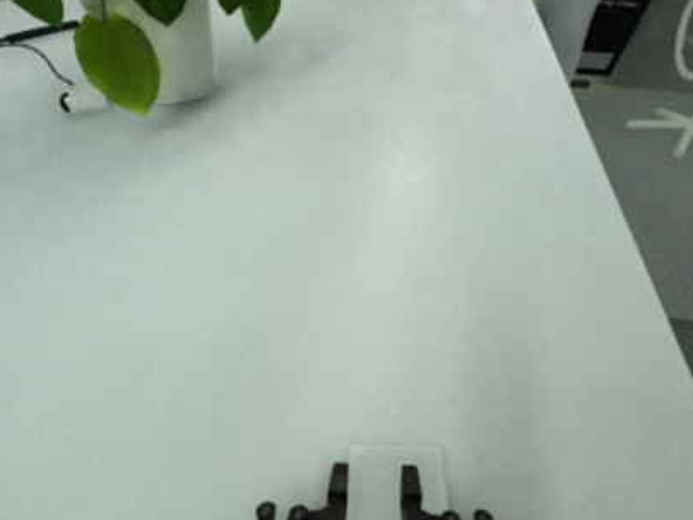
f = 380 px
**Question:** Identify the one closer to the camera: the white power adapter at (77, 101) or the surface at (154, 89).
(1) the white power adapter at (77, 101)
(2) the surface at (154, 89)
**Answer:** 2

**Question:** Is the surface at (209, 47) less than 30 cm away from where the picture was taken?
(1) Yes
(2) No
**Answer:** 2

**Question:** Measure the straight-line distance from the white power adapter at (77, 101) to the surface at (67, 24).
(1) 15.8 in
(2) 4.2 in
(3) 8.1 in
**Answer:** 1

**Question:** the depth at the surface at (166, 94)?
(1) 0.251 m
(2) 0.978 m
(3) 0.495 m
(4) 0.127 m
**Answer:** 3

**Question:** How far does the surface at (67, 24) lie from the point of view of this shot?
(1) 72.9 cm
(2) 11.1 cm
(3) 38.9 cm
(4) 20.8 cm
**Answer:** 1

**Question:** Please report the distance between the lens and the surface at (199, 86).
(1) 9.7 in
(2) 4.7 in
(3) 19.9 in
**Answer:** 3

